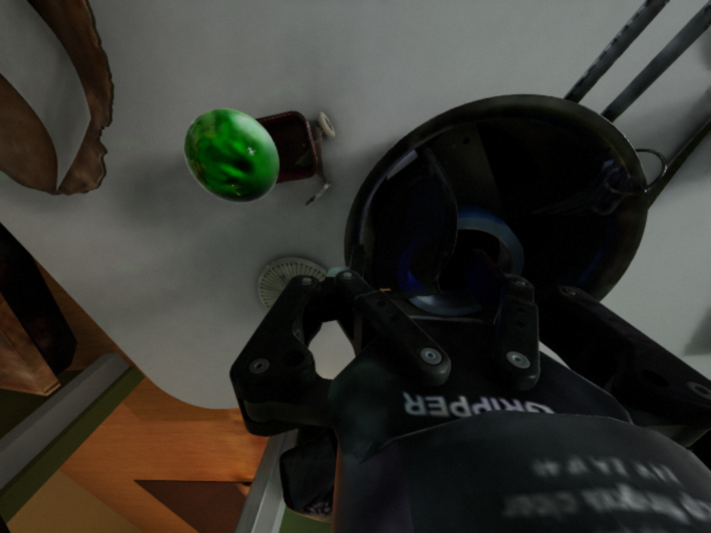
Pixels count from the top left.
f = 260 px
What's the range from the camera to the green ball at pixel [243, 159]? 17.0 cm
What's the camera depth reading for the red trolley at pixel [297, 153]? 22.3 cm
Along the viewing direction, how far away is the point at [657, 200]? 23.2 cm
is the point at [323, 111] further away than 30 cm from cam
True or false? false
